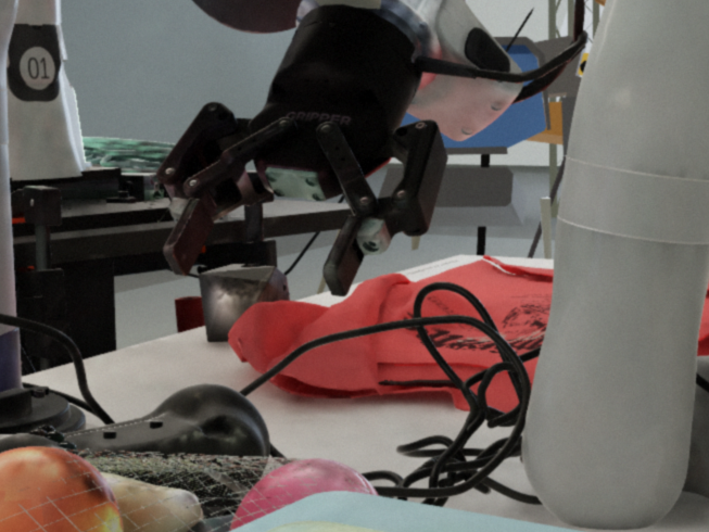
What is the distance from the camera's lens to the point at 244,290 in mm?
1075

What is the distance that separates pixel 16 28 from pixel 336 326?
48.1cm

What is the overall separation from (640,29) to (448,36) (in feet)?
0.66

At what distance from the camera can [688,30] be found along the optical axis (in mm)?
627

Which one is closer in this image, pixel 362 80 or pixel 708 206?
pixel 708 206

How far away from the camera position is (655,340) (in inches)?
24.66

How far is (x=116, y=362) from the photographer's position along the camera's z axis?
3.383 ft

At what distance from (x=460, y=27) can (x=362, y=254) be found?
15.8cm

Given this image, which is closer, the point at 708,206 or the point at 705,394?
the point at 708,206

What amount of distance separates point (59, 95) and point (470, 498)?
78.3cm

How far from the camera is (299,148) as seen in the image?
78.2cm

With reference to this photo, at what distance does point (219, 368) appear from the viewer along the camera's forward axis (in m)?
1.00

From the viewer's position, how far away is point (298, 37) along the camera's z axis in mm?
806

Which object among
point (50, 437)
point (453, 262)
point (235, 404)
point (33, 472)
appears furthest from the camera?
point (453, 262)

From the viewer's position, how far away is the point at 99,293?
1.32 metres

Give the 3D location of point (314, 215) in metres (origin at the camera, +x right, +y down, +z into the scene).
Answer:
(-0.038, -0.048, 1.402)

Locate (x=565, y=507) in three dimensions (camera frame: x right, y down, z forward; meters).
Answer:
(0.091, 0.104, 0.640)

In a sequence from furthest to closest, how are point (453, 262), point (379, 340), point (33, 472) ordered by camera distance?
point (453, 262)
point (379, 340)
point (33, 472)

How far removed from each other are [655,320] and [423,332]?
0.461ft

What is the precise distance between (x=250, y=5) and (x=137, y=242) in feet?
1.21

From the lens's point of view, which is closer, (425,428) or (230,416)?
(230,416)

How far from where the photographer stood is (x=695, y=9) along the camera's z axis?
2.069ft

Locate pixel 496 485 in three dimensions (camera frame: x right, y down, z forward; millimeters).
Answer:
(63, 98, 662)
